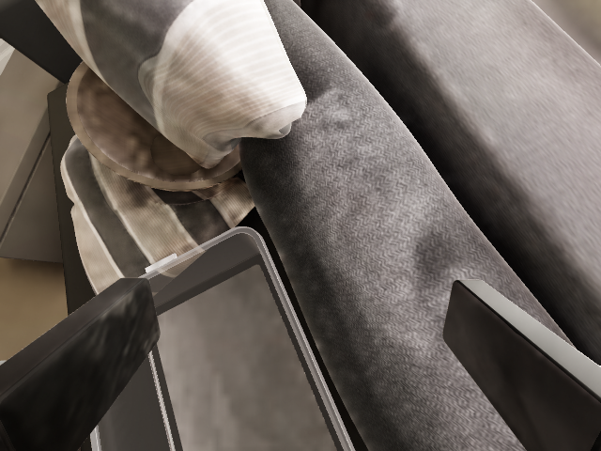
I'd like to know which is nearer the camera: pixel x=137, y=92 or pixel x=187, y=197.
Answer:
Pixel x=137, y=92 sits closer.
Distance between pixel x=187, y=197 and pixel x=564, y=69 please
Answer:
583 mm or so.
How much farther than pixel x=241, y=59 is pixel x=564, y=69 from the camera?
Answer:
It's 36 mm deeper.
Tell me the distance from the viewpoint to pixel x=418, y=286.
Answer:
The depth is 200 mm.
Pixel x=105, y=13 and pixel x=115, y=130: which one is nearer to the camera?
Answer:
It looks like pixel x=105, y=13 is nearer.
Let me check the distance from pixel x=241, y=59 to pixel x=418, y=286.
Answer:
approx 213 mm
